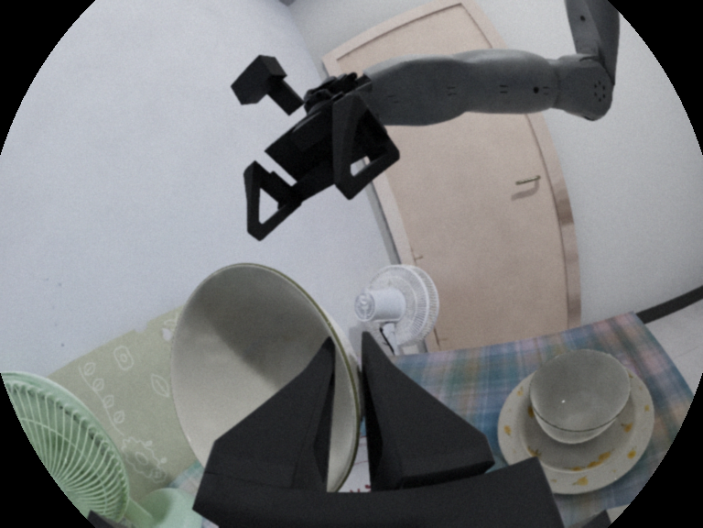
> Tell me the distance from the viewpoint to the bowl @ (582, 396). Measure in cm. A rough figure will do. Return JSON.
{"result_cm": 20}
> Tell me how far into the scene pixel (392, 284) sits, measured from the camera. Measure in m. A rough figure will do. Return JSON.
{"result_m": 0.89}
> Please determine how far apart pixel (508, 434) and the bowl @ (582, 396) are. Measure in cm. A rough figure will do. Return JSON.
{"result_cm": 12}
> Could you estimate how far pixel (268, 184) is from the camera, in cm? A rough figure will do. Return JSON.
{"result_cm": 22}
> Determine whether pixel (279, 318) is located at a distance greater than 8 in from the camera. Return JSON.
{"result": false}
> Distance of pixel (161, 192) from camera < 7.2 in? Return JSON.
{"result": false}
